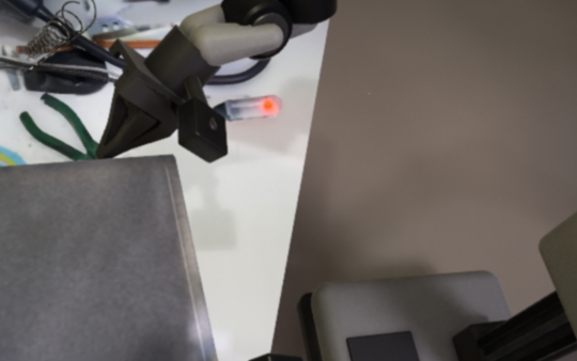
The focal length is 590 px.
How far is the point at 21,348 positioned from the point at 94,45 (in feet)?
1.272

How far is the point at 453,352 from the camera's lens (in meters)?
1.241

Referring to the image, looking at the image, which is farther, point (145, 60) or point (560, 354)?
point (560, 354)

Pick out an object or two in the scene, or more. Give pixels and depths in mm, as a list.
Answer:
- green handled pliers (68, 111): 661 mm

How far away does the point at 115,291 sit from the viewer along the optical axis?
1.579 feet

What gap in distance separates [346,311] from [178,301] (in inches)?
31.13

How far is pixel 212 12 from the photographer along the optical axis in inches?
21.78

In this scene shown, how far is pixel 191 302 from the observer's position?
0.492 meters

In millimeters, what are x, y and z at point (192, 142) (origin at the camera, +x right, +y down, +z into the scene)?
(-78, -31, 480)

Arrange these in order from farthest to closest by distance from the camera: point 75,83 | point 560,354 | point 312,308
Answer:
point 312,308
point 560,354
point 75,83

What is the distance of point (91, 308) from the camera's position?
46.9cm

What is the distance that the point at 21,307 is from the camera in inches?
17.94

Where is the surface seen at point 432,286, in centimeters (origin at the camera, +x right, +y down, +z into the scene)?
(32.5, 24.0, 131.8)

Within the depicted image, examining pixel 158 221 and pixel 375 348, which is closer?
pixel 158 221

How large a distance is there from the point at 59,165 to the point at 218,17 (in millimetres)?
199

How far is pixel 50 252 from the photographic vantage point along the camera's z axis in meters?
0.485

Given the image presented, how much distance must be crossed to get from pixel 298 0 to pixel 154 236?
0.252 m

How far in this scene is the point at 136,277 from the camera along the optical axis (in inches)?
19.37
